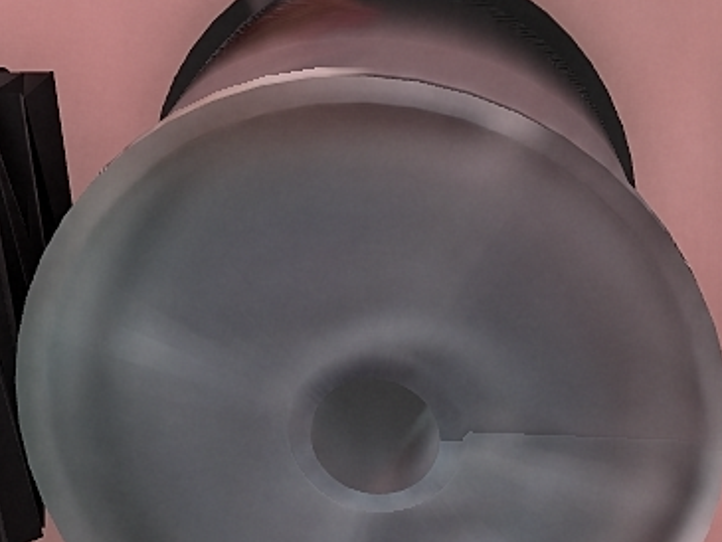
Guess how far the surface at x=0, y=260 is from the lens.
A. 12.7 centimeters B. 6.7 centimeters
B.
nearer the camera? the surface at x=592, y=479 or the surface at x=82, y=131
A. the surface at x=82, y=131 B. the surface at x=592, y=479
B.
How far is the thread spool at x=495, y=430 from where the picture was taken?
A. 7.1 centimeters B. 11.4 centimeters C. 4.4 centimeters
A.
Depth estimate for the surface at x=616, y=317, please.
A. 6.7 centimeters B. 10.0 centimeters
A.
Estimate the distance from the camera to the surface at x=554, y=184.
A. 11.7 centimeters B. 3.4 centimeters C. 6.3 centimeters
C.
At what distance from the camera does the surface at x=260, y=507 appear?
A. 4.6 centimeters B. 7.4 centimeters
B.
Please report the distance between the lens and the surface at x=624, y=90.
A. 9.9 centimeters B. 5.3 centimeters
A.
